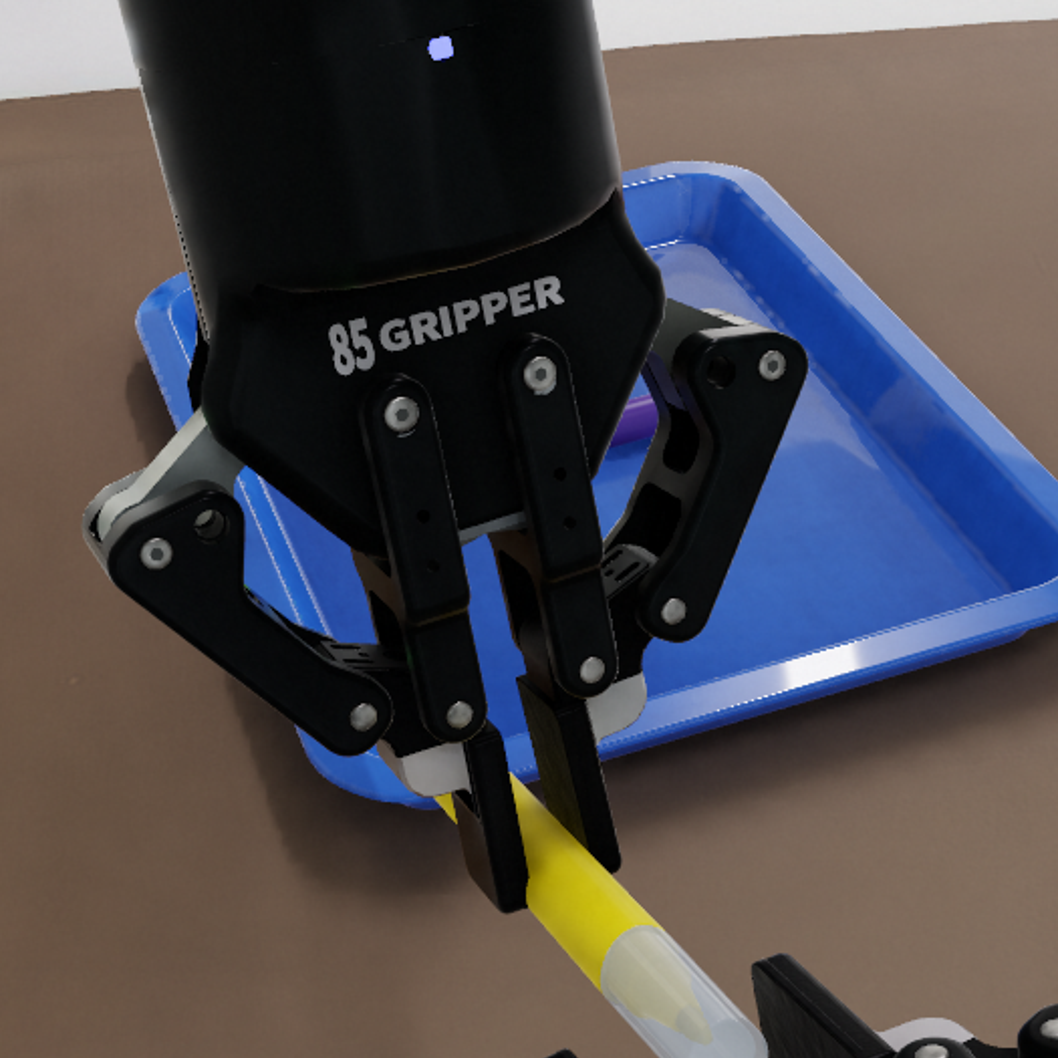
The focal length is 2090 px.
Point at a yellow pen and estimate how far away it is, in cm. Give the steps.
Pixel: (559, 877)
Endpoints: (529, 908), (588, 851)
Size in pixels = sqrt((588 - 529)^2 + (908 - 851)^2) = 82 px
Real size: about 1.5 cm
Distance = focal length * real size / size in pixels = 2090 * 1.5 / 82 = 38.2 cm
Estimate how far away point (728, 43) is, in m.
1.029
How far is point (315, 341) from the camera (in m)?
0.341
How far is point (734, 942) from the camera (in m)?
0.587
